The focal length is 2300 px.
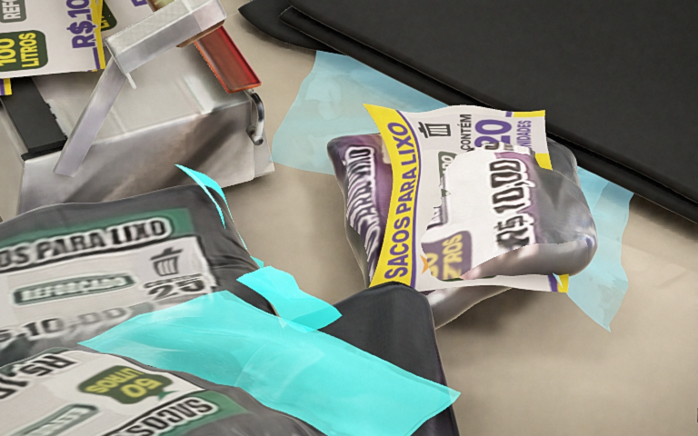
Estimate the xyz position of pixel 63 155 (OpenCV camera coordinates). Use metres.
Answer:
(-0.144, -0.031, 1.159)

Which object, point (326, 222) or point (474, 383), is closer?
point (474, 383)

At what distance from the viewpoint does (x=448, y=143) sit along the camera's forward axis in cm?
119.3

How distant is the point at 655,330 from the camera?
1.148 metres

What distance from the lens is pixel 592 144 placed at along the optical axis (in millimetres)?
1225

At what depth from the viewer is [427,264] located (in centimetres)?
111.8

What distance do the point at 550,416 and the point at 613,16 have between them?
0.305 m

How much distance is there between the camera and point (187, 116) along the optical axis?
1.181 metres

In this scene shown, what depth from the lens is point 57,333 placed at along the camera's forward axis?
105.7cm

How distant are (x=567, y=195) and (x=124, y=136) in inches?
8.92

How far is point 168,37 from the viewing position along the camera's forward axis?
1120mm

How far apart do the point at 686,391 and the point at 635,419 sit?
1.28 inches

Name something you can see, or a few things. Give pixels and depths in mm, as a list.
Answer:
- purple label pack (492, 194): 1148 mm

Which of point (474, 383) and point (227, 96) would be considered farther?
point (227, 96)

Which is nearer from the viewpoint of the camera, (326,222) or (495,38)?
(326,222)

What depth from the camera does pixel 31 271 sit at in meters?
1.118

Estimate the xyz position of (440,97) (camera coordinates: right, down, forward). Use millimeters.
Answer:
(50, -67, 1272)

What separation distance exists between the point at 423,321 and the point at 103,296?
0.154 meters
